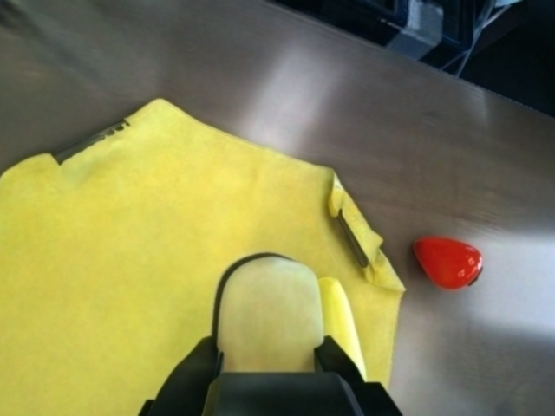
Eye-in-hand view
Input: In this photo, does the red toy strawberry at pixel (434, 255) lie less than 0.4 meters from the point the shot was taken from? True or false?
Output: True.
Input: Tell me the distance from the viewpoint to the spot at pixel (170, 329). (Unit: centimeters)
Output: Roughly 16.4 centimeters.
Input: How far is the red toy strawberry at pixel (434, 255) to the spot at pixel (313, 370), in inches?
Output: Roughly 6.3 inches.
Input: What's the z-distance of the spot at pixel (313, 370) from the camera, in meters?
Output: Roughly 0.101 meters.
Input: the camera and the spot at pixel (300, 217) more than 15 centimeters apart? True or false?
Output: True.
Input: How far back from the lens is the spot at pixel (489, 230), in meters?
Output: Roughly 0.271 meters.
